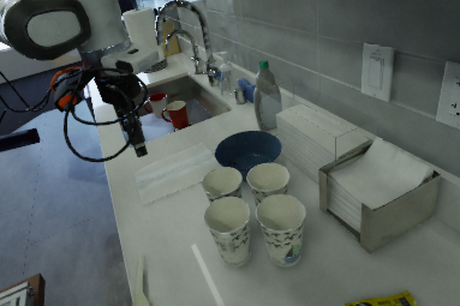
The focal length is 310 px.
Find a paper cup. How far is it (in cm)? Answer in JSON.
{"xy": [232, 213], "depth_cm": 62.8}
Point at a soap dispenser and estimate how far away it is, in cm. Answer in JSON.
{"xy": [228, 73], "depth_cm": 122.9}
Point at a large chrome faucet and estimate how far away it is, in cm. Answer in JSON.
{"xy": [202, 22], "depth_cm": 128.1}
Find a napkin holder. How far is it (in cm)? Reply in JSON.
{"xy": [404, 215], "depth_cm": 57.4}
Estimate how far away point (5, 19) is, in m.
0.423
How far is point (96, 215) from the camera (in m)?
2.090
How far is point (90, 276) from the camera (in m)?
1.678
